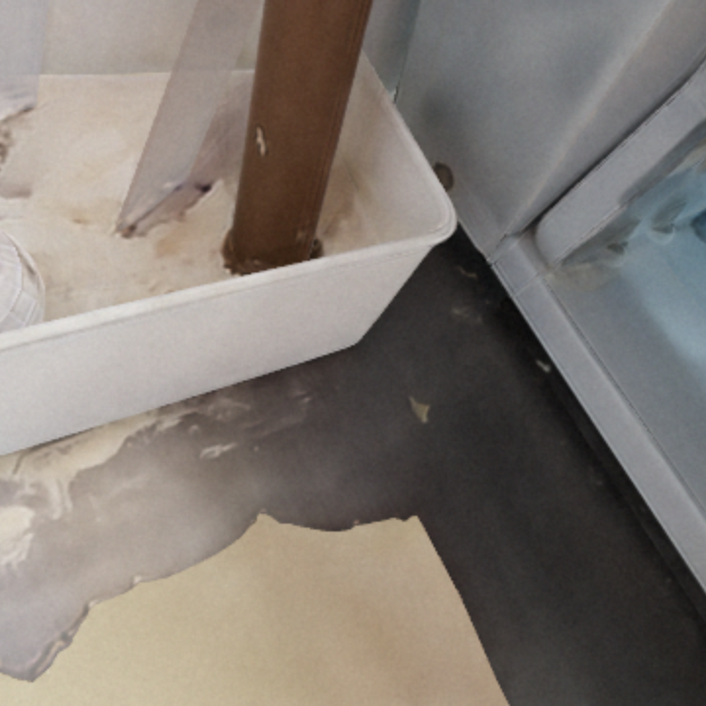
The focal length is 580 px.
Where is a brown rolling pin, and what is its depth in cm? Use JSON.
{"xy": [277, 151], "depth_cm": 18.0}
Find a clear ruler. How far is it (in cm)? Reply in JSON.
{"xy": [150, 183], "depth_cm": 19.2}
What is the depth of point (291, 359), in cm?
23.0
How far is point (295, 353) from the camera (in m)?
0.226
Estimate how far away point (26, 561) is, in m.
0.191
